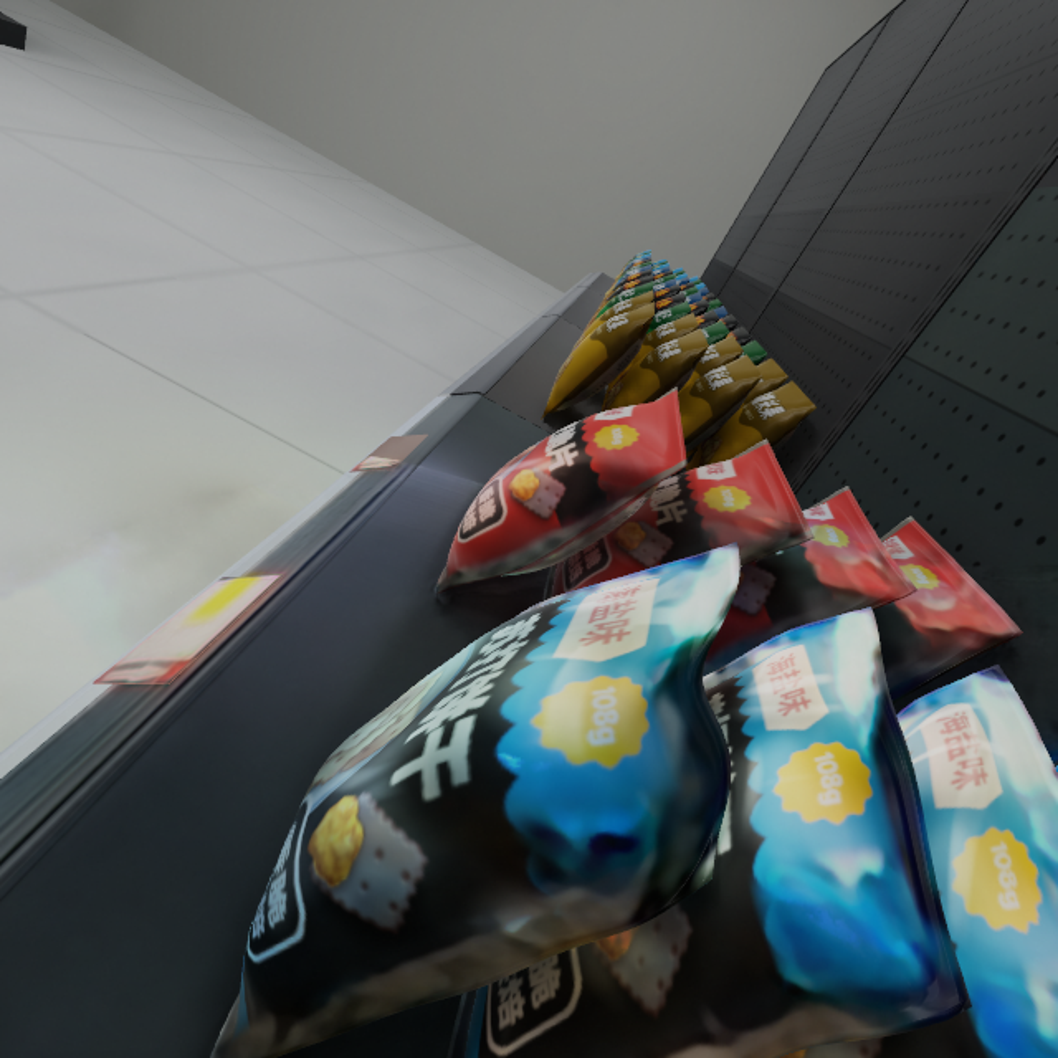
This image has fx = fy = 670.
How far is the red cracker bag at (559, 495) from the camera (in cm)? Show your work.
Physical span ≈ 16.0 cm
Edge pixels: (446, 564), (681, 423)
Apparent span = √((681 − 446)² + (564 − 423)²) = 274 px
Depth = focal length × physical span / apparent span = 670 × 16.0 / 274 = 39.1 cm
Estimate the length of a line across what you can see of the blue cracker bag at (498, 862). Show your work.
Physical span ≈ 8.4 cm
Edge pixels: (426, 677), (537, 963)
Apparent span = √((537 − 426)² + (963 − 677)²) = 307 px
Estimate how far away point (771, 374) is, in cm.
89.2
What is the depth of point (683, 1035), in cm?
16.7
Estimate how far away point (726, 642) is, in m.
0.374
